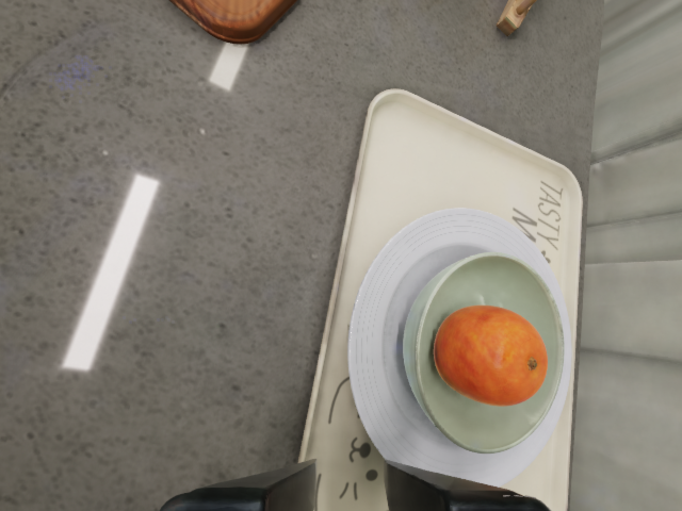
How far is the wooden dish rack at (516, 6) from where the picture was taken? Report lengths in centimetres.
34.4 cm

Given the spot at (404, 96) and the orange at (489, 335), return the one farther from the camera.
The spot at (404, 96)

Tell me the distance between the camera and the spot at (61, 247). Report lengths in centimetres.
19.6 cm

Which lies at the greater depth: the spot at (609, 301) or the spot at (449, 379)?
The spot at (609, 301)

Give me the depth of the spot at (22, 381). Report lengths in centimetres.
18.3 cm

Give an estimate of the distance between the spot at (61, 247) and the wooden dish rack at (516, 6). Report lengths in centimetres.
48.5 cm

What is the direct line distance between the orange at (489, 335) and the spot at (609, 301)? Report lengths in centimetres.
24.1 cm

